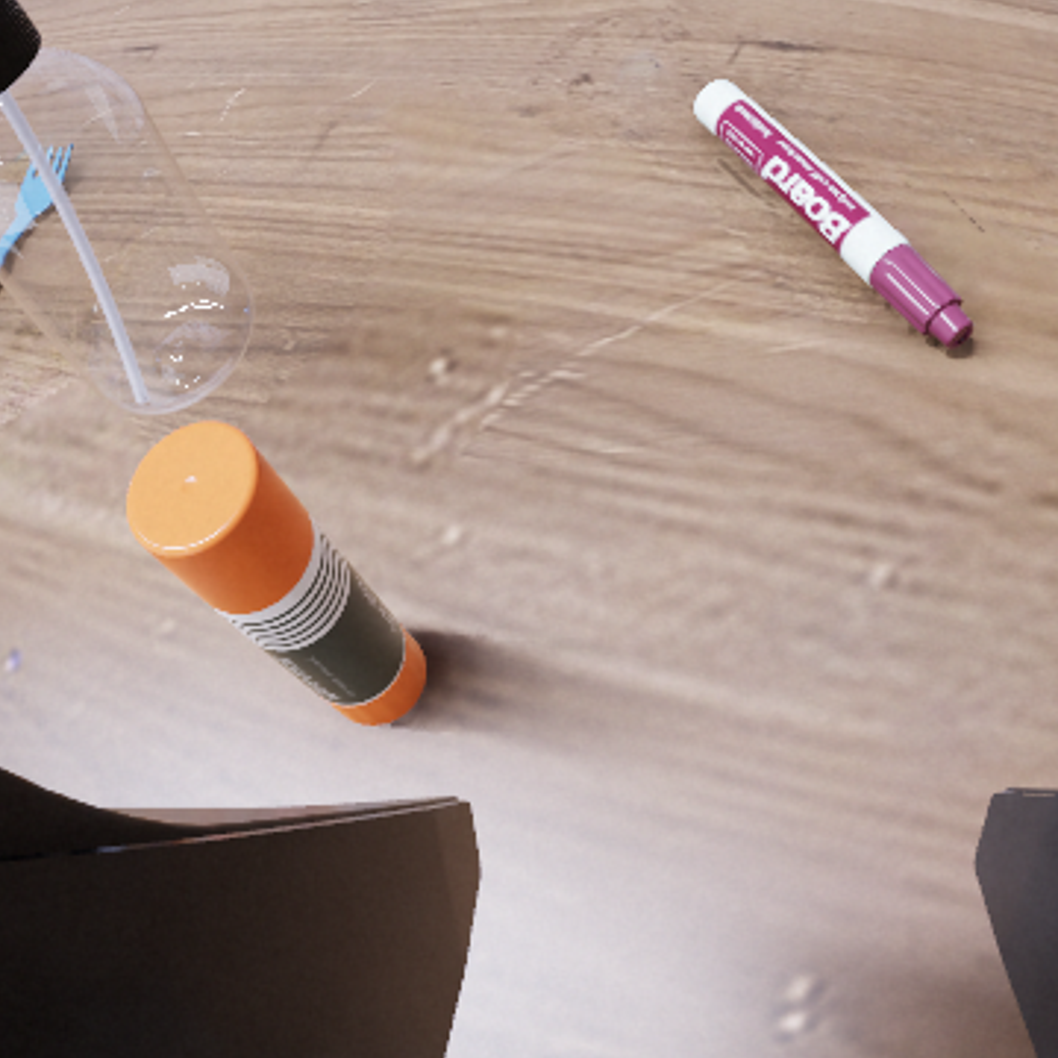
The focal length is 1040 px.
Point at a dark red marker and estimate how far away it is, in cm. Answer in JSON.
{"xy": [794, 186], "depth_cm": 30.3}
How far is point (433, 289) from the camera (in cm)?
31.6
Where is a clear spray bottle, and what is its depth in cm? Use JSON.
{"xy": [80, 254], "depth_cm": 23.0}
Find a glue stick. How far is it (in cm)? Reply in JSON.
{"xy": [357, 624], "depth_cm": 21.2}
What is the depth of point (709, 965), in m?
0.218
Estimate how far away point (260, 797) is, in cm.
24.5
